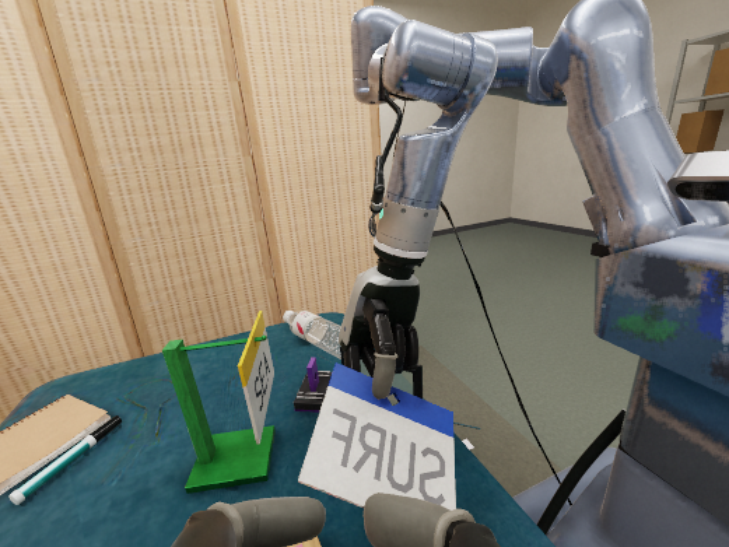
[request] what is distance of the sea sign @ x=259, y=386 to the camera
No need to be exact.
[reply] 39 centimeters.
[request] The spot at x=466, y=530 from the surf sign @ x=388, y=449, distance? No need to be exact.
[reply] 20 centimeters.
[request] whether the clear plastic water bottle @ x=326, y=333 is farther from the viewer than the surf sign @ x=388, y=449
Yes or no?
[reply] Yes.
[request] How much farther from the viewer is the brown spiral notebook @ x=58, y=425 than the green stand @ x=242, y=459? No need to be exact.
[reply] 8 centimeters.
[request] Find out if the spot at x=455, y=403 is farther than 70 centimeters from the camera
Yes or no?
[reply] Yes.
